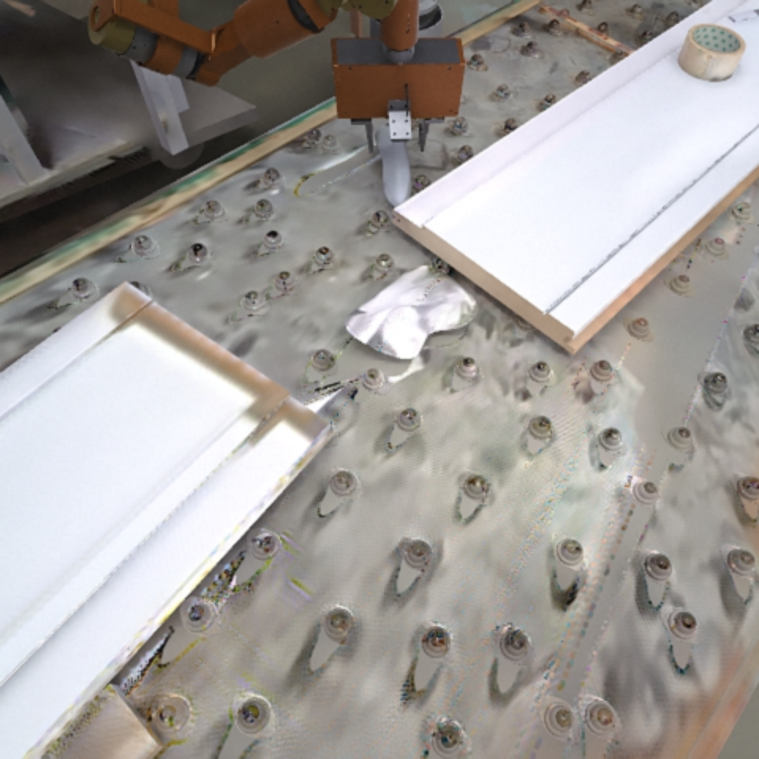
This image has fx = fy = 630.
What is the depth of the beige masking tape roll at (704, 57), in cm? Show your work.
True size ≈ 9.2 cm
Opposite edges: (684, 39), (736, 65)
Size in pixels = √((736 − 684)² + (65 − 39)²) = 58 px
Depth = focal length × true size / size in pixels = 630 × 9.2 / 58 = 99.9 cm
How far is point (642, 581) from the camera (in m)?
0.628
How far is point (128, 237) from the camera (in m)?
0.812
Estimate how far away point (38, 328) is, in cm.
72.8
